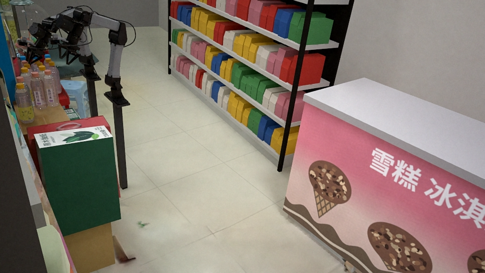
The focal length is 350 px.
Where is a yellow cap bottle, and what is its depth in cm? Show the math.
Position in the image: (26, 116)
Endpoints: (20, 88), (28, 123)
Apparent span = √((28 − 20)² + (123 − 88)²) = 36 px
Physical span ≈ 17.3 cm
Depth = focal length × physical span / apparent span = 350 × 17.3 / 36 = 168.2 cm
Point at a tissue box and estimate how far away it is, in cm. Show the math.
Position in the image: (88, 203)
Endpoints: (72, 129), (89, 228)
Apparent span = √((89 − 72)² + (228 − 129)²) = 100 px
Physical span ≈ 48.2 cm
Depth = focal length × physical span / apparent span = 350 × 48.2 / 100 = 168.7 cm
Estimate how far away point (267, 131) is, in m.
3.008
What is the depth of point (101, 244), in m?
1.840
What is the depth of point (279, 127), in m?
3.015
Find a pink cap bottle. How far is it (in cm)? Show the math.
Position in the image: (35, 87)
Endpoints: (35, 77), (42, 109)
Apparent span = √((42 − 35)² + (109 − 77)²) = 33 px
Physical span ≈ 17.4 cm
Depth = focal length × physical span / apparent span = 350 × 17.4 / 33 = 184.5 cm
